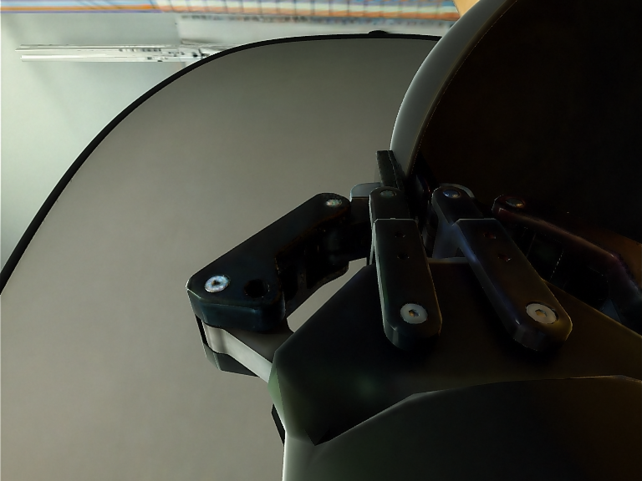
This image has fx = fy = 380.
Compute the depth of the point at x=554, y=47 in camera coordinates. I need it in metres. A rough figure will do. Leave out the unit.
0.20
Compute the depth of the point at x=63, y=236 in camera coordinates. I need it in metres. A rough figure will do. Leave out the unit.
0.71
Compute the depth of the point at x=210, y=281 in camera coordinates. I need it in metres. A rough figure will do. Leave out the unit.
0.09
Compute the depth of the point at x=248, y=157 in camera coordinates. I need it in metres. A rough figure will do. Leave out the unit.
0.81
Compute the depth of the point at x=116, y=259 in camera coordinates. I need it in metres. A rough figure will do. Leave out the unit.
0.68
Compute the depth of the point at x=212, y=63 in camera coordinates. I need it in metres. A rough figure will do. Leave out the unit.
1.01
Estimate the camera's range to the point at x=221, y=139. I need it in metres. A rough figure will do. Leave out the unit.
0.84
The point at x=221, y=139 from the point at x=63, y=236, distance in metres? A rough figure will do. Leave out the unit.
0.37
